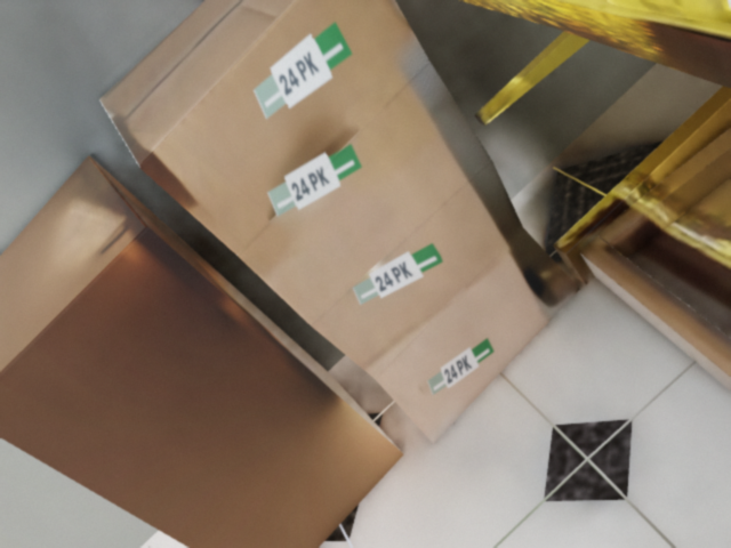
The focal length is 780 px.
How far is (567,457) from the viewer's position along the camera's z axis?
1086mm

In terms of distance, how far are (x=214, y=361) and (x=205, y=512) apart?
238 mm

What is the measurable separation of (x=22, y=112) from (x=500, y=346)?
30.99 inches

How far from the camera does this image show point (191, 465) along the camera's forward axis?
1.073m

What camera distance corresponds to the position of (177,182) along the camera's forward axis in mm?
906

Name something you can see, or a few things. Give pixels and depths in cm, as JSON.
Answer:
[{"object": "brown carton", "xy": [94, 373], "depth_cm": 96.0}, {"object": "cardboard box", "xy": [479, 214], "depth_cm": 113.7}]

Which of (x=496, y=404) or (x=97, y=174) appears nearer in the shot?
(x=97, y=174)

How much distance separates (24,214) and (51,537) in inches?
24.39

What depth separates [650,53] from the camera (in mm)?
512

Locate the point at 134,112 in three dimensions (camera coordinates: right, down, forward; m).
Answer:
(-0.294, -0.205, 0.992)

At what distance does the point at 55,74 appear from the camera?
1.089 m

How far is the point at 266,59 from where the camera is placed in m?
0.891

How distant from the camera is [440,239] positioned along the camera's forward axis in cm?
111.8

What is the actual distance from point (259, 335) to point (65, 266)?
26.4 centimetres

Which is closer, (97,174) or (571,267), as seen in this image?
(97,174)

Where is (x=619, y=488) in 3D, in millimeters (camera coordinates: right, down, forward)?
(330, 278, 1014)

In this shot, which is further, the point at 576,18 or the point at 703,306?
the point at 703,306

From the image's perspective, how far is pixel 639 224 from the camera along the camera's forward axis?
1.203 meters
